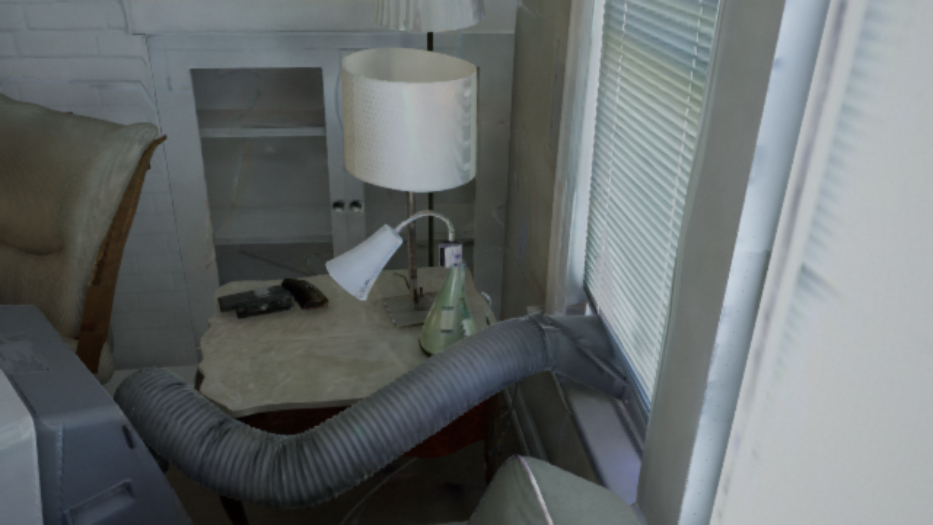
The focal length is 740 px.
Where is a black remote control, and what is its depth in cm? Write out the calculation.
Location: (266, 308)
Edges: (236, 312), (292, 303)
Span in the image = sqrt((292 - 236)^2 + (312 - 303)^2) = 57 px
Real span: about 13.6 cm
Distance from the camera = focal length * real span / span in the image = 740 * 13.6 / 57 = 176.6 cm
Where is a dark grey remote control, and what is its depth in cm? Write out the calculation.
Location: (244, 299)
Edges: (218, 305), (288, 291)
Span in the image = sqrt((288 - 218)^2 + (305 - 291)^2) = 71 px
Real span: about 17.2 cm
Distance from the camera = focal length * real span / span in the image = 740 * 17.2 / 71 = 179.3 cm
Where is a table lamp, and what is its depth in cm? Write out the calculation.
Location: (411, 131)
Edges: (344, 133), (476, 133)
Span in the image = 476 - 344 = 132 px
Real span: about 28.2 cm
Distance from the camera = focal length * real span / span in the image = 740 * 28.2 / 132 = 158.1 cm
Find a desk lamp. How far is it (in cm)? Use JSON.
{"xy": [373, 251], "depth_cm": 151.5}
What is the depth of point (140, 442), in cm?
119.5
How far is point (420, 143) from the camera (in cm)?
149.6
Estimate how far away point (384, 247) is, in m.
1.516
